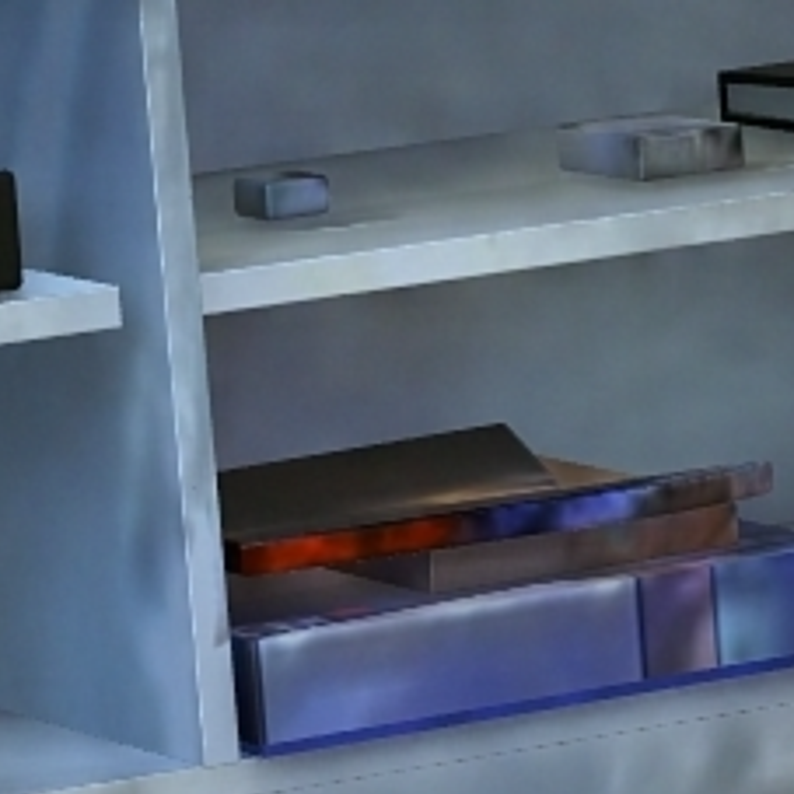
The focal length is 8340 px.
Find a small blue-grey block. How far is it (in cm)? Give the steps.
Pixel: (288, 194)
Endpoints: (235, 195), (327, 195)
Span in pixels = 327 - 235 = 92 px
True span: about 3.8 cm
Depth = focal length * true span / span in pixels = 8340 * 3.8 / 92 = 344.5 cm
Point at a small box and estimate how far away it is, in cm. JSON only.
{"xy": [610, 141], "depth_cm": 338.9}
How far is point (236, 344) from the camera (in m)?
3.539
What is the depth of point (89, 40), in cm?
320.6
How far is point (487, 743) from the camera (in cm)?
327.9
